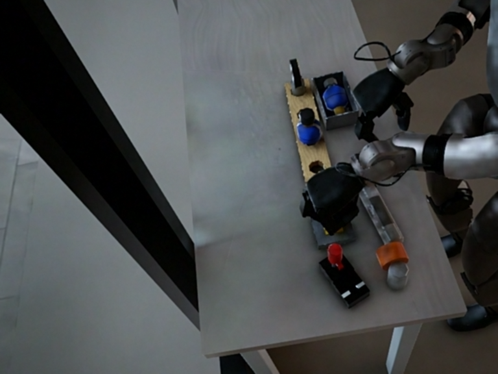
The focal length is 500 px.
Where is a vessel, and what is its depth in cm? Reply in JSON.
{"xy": [312, 132], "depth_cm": 98.3}
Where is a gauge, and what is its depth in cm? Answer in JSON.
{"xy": [301, 91], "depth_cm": 108.8}
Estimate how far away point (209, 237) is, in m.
0.98
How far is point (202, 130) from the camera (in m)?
1.13
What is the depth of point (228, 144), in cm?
109.2
